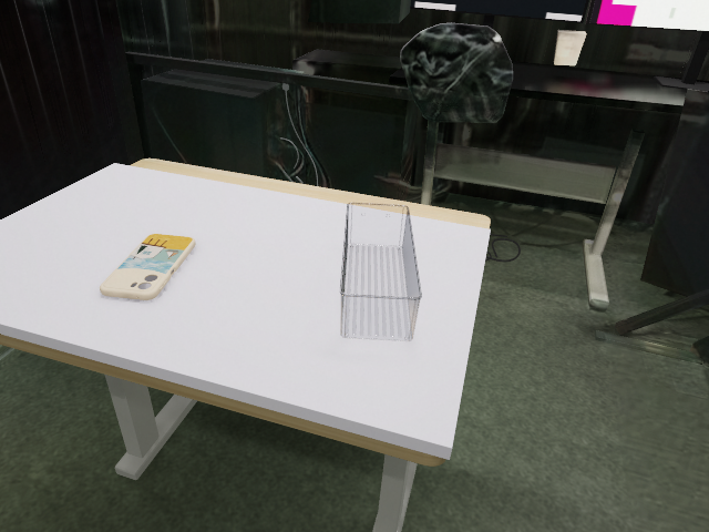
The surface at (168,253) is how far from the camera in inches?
approximately 30.8 inches
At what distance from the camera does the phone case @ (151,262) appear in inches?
approximately 29.9 inches
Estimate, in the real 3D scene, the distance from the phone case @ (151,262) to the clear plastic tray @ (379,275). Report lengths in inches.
approximately 13.4 inches
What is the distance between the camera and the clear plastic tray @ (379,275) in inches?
approximately 30.6 inches
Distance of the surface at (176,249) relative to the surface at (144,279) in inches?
approximately 3.5 inches
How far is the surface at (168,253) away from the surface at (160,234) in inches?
approximately 2.6 inches
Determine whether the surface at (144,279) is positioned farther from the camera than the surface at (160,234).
no
